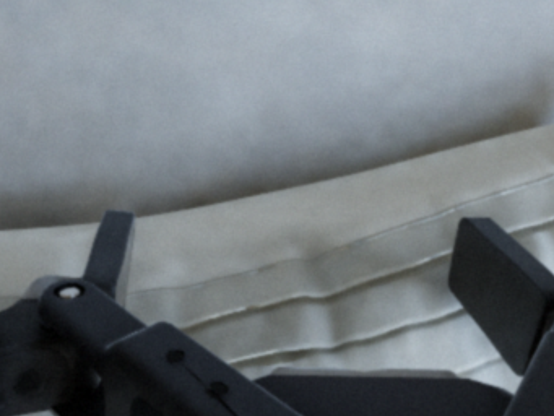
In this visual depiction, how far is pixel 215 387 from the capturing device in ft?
0.28

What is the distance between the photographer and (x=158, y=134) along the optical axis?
0.22 meters

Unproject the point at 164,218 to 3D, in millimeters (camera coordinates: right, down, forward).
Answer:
(-41, 4, 213)

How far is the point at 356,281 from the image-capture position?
17.9cm

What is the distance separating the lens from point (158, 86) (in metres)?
0.21

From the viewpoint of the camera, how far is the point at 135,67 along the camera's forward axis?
205mm

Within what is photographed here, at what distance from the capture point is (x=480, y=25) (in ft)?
0.75

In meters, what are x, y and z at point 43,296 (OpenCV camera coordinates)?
(-0.043, 0.016, 0.105)

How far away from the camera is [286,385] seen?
0.10 metres

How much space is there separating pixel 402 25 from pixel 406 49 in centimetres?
1.0

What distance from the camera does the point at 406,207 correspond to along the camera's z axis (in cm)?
19.7

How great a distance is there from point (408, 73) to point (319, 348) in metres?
0.12

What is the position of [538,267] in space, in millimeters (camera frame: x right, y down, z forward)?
(55, 12, 141)

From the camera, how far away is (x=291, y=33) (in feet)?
0.69
